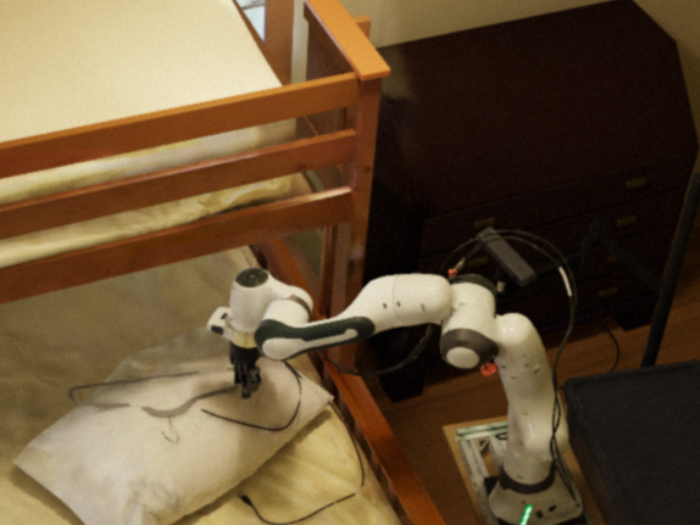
Operator: The spot at (627, 118) vs the dark rectangular container at pixel (656, 422), which is nearer the lens? Reply in plain English.
Robot: Looks like the dark rectangular container at pixel (656, 422).
Operator: Please report the distance between the lens and the bunk bed at pixel (322, 124). Roughly is fine. Reply in plain English.
Robot: Depth: 11 feet.
Operator: Checking: how far is the white pillow at pixel (118, 469) from my camera right now? Roughly is fine. Reply in plain English.
Robot: Roughly 11 feet.
Operator: The spot at (85, 448) is how far from the camera? Roughly is fine. Reply in plain English.
Robot: It's roughly 11 feet from the lens.
